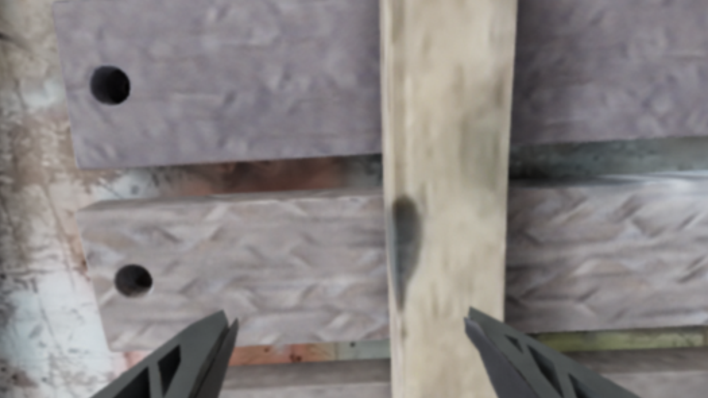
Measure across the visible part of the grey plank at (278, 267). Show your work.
Actual span ≈ 13.4 cm
Opposite edges: (90, 276), (387, 262)
Span in the image = √((387 - 90)² + (276 - 262)²) = 297 px
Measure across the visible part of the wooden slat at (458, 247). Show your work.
Actual span ≈ 4.6 cm
Opposite edges: (385, 244), (505, 249)
Span in the image = √((505 - 385)² + (249 - 244)²) = 120 px
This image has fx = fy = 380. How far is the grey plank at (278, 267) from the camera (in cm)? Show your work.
Distance = focal length × actual span / span in the image = 380 × 13.4 / 297 = 17.1 cm
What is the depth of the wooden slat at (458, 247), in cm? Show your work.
Distance = focal length × actual span / span in the image = 380 × 4.6 / 120 = 14.6 cm
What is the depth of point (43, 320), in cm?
19.7
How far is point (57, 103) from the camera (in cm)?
17.9
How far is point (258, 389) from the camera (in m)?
0.182
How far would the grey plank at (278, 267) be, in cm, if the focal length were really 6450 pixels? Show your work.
Distance = focal length × actual span / span in the image = 6450 × 13.4 / 297 = 291.0 cm
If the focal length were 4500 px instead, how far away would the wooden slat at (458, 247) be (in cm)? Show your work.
Distance = focal length × actual span / span in the image = 4500 × 4.6 / 120 = 172.5 cm
